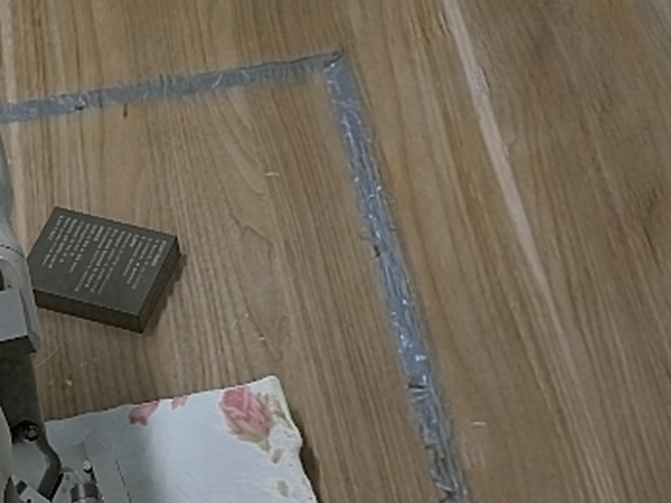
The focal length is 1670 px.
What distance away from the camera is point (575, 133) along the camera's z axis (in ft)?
3.965

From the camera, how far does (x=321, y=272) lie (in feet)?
3.760

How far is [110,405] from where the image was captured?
1091 millimetres

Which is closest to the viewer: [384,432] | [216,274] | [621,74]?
[384,432]

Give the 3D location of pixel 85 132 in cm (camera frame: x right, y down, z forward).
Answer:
(-18.4, -8.8, 123.6)

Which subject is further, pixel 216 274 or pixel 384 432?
pixel 216 274

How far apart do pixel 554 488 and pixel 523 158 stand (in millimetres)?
268

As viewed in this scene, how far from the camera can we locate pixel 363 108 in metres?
1.234

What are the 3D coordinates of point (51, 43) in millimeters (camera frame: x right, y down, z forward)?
(-219, -160, 1292)

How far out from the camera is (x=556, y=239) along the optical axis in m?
1.152

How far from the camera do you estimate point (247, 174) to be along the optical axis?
47.34 inches

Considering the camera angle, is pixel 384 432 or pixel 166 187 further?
pixel 166 187

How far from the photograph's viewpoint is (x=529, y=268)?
1138mm

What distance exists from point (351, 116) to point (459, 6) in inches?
5.45

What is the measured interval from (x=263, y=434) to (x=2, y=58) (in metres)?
0.422

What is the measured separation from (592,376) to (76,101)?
1.460ft

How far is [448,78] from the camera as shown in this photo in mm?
1248
